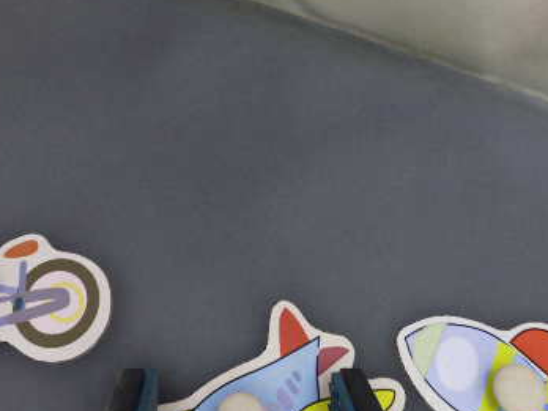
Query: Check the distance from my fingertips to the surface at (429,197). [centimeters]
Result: around 8.7cm
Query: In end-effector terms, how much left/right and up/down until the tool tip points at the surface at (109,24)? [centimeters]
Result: left: 4.8cm, then up: 10.4cm
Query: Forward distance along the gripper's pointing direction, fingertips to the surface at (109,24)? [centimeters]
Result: around 7.6cm
